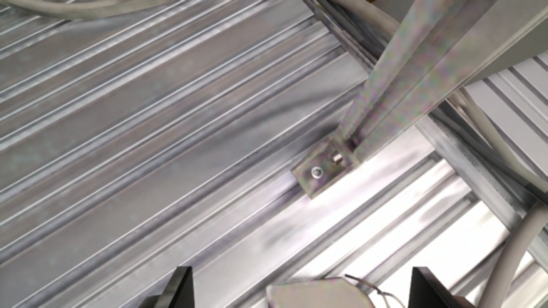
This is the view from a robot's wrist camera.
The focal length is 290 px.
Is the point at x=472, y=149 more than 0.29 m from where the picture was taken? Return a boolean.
False
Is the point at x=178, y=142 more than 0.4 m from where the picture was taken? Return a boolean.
False
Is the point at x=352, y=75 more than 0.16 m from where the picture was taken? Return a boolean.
True
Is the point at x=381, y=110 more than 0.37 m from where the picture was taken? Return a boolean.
False
